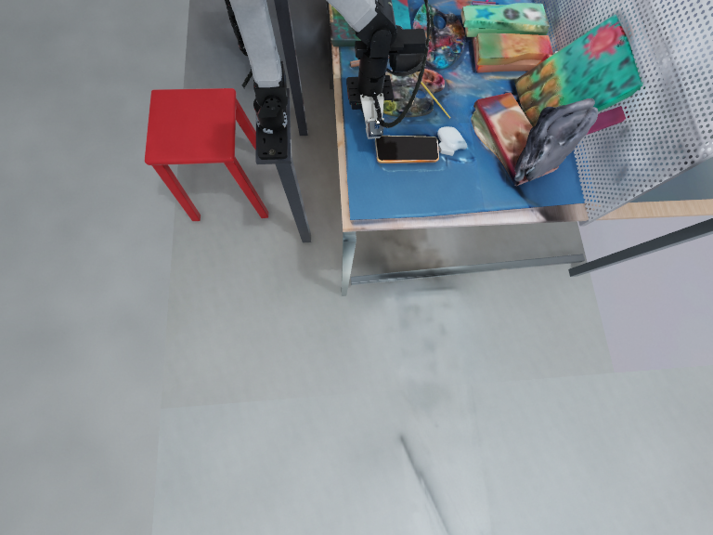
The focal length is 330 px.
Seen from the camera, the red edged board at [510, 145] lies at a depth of 80.1 cm.
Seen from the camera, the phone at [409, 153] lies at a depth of 80.5 cm.
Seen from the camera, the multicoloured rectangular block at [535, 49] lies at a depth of 86.9 cm.
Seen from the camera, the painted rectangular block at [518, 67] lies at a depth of 88.6 cm.
